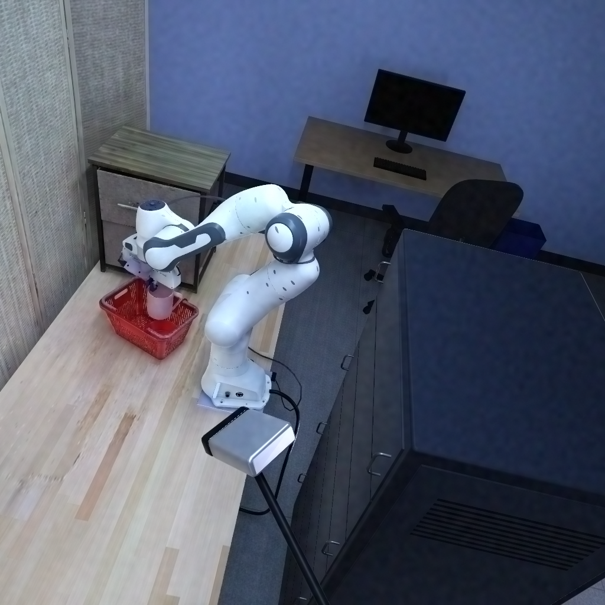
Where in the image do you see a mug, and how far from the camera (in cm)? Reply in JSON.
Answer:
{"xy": [160, 303], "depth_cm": 151.9}

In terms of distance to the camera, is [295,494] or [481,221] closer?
[295,494]

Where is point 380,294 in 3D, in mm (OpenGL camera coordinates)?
(198, 20, -1246)

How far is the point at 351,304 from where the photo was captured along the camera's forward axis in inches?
129.01

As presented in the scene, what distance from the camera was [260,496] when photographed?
7.112ft

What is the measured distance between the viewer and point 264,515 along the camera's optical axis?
2.108 meters

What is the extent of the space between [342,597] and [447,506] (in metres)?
0.475

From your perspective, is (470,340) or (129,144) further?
(129,144)

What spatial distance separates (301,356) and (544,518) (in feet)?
6.898

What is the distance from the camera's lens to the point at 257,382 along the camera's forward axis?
1.533 meters

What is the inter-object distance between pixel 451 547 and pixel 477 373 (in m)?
0.319

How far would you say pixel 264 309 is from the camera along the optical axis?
1.281 m

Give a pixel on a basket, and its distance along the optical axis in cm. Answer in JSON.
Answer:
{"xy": [161, 345], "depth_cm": 155.3}

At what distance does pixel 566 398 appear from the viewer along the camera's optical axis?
850mm

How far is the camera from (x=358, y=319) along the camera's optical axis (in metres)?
3.175

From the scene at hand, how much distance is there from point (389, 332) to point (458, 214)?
68.72 inches

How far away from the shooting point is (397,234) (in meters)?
3.128

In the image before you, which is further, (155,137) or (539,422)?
(155,137)

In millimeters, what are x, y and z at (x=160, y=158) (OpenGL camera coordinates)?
(-491, 497, -1685)
